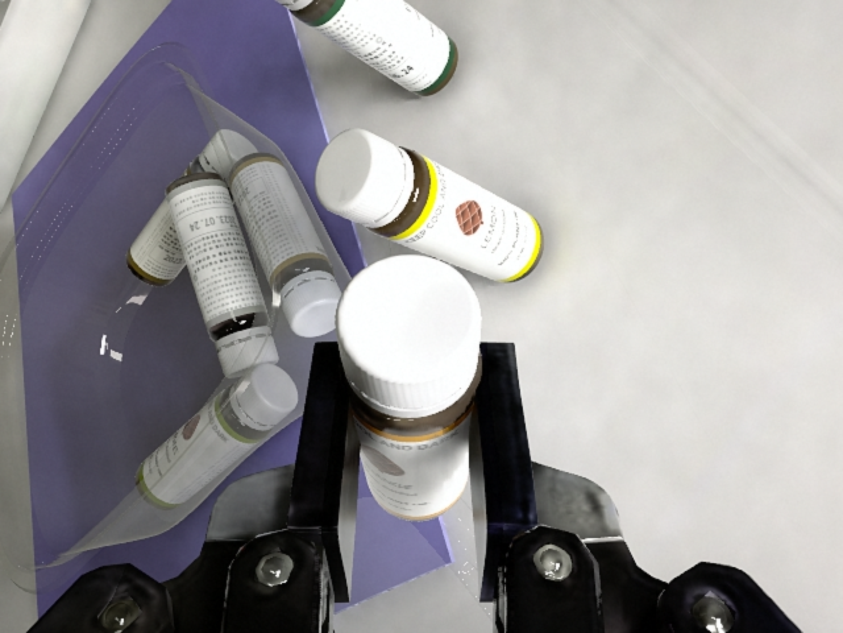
> how far do the fingers have to go forward to get to the white bottle near (391, 34)
Use a full sentence.
Ignoring sideways offset, the white bottle near (391, 34) is ahead of the fingertips along the tool axis by 14.7 centimetres.
> How much left-right adjustment before the fingers are lined up with the white bottle near (391, 34)? Use a full sentence.
Relative to the jaws, the side-to-side position of the white bottle near (391, 34) is 0.8 centimetres to the left.
